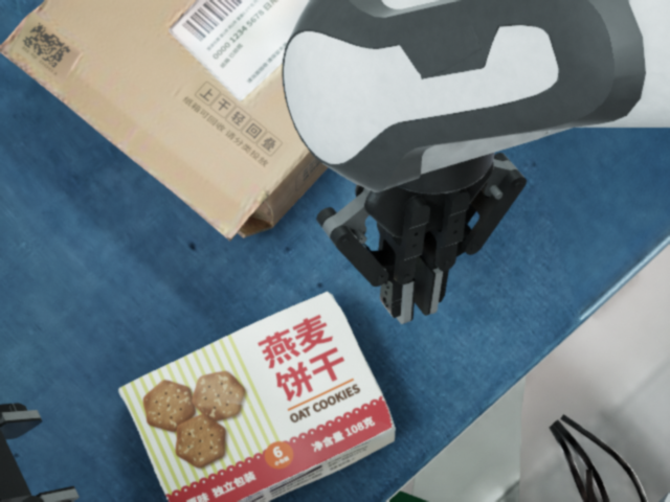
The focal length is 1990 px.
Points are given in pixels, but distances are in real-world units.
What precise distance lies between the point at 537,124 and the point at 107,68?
1.797ft

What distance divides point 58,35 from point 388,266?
0.960ft

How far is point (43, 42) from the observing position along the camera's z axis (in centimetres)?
129.8

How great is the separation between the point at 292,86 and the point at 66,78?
39.5 cm

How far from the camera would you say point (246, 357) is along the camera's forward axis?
49.81 inches

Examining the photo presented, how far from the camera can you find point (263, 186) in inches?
49.93

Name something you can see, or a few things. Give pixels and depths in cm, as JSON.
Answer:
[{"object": "cookie box", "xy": [196, 413], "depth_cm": 125.3}]

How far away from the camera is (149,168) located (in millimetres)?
1274

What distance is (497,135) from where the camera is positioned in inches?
32.48

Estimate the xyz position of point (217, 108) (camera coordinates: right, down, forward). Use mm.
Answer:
(-76, -92, 1283)

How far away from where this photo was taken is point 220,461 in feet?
4.09

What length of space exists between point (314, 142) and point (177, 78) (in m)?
0.38

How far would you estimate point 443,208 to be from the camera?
1.15 m

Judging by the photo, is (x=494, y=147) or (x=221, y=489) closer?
(x=494, y=147)

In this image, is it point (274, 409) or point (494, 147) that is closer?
point (494, 147)

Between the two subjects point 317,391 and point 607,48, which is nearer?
point 607,48

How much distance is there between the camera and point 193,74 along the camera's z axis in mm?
1290

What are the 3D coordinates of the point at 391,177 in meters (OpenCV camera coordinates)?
(0.026, -0.034, 0.915)
